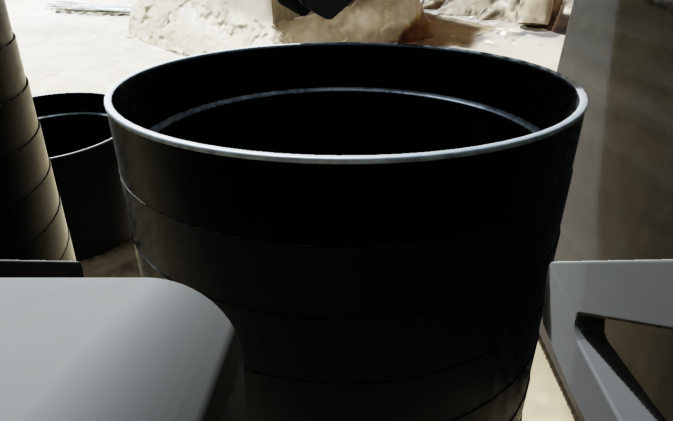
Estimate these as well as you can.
Prompt: Does the spot at column 311, row 267 or the spot at column 33, row 154 sit farther from the camera?
[A] the spot at column 33, row 154
[B] the spot at column 311, row 267
Response: A

Prompt: distance camera the spot at column 432, row 412
[A] 9.2 cm
[B] 13.9 cm
Response: B

Prompt: Say which is nearer to the lens: the spot at column 77, row 213 or the spot at column 329, row 248.
[A] the spot at column 77, row 213
[B] the spot at column 329, row 248
Response: B

Prompt: Along the viewing direction, how far away is the spot at column 317, row 389?
[A] 20.9 cm
[B] 8.1 cm
[C] 5.1 cm
[D] 13.0 cm
Response: D

